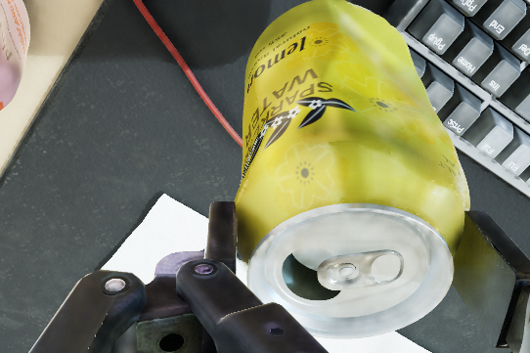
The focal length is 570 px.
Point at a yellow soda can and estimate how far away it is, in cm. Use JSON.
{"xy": [328, 186], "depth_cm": 13.9}
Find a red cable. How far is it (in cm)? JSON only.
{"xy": [201, 95], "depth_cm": 30.8}
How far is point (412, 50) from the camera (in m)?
0.275
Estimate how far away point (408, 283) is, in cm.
15.7
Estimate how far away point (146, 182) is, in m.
0.353
